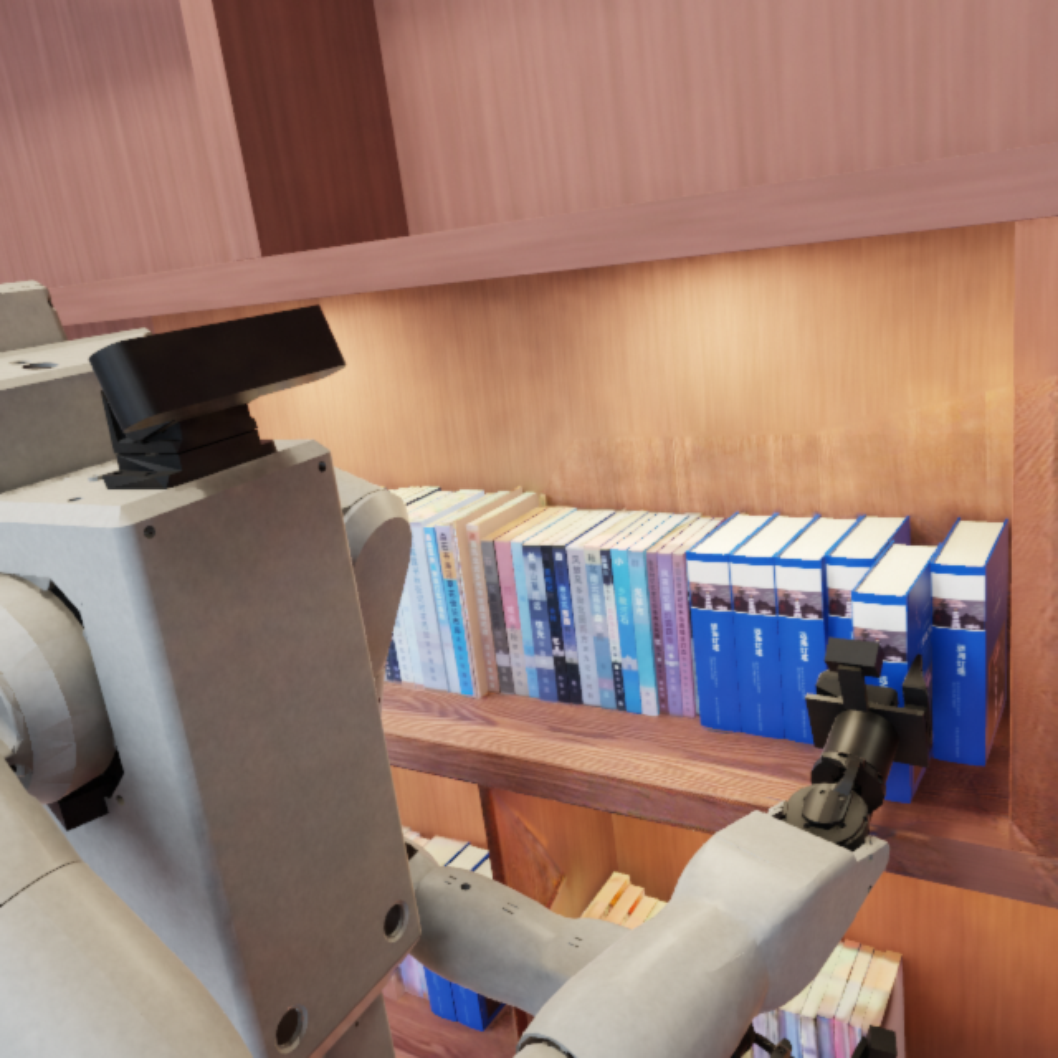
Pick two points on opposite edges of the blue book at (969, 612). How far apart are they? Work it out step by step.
Real size: about 25.3 cm
Opposite edges: (969, 521), (969, 765)
Size in the image = 765 - 521 = 244 px
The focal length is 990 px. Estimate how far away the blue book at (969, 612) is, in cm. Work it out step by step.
Distance = focal length * real size / size in the image = 990 * 25.3 / 244 = 102.7 cm
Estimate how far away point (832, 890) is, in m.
0.722
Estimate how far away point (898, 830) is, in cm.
91.4
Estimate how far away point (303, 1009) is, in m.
0.705
